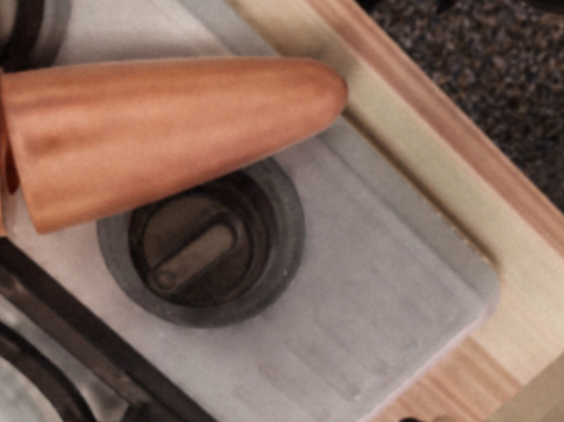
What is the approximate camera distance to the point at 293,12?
226 millimetres

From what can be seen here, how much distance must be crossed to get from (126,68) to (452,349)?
108 mm

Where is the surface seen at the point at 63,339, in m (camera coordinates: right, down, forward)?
(-0.051, 0.030, 0.223)

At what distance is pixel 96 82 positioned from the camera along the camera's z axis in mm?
189

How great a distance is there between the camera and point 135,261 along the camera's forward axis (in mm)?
218

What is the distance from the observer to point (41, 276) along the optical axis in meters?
0.226

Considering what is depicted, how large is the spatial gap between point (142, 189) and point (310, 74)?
4.2 centimetres

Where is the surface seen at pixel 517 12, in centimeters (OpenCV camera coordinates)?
(17.8, -14.9, 75.0)

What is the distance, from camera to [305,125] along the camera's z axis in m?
0.202

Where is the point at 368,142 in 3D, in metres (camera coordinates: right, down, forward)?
(0.021, -0.016, 0.234)

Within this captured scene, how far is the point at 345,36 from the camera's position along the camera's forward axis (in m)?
0.228

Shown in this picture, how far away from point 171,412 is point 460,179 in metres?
0.090

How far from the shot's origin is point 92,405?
0.238 meters

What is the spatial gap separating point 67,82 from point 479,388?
0.134m

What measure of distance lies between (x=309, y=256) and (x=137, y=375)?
0.050m

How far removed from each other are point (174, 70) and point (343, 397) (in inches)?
3.70

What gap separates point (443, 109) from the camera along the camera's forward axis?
0.763 ft

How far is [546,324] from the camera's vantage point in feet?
0.811
